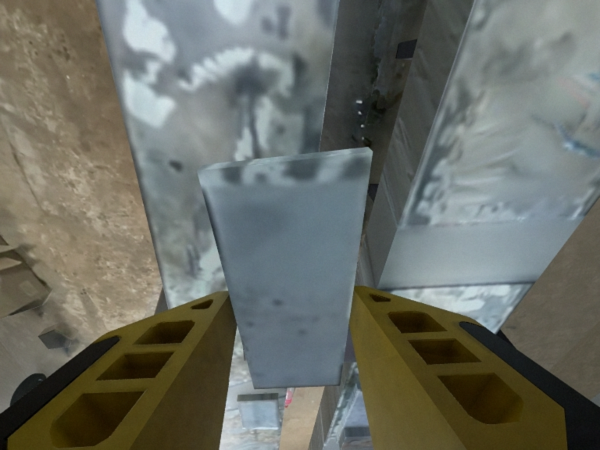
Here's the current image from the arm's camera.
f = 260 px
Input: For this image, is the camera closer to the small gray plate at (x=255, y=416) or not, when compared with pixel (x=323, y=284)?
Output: nope
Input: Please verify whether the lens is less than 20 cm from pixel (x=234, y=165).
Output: yep
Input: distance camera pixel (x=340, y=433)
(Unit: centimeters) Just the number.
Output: 23.7
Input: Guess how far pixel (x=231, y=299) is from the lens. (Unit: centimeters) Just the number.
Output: 8.6
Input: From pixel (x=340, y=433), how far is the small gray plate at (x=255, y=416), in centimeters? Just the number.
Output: 8.6
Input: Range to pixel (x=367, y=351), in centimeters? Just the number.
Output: 7.5
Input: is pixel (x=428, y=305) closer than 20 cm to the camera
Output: yep
